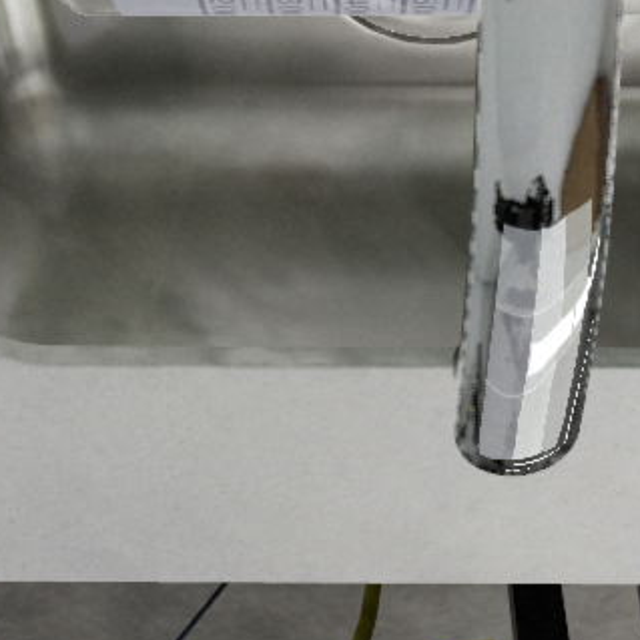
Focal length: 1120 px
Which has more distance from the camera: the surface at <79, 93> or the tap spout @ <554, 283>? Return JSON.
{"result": "surface at <79, 93>"}
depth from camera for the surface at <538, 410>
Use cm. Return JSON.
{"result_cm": 21.1}
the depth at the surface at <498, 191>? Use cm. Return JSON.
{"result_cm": 19.1}
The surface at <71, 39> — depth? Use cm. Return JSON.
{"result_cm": 49.5}
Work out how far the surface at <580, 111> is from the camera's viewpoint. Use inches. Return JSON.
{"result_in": 7.3}
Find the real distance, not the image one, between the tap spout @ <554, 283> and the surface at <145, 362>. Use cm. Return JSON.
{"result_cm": 25.4}
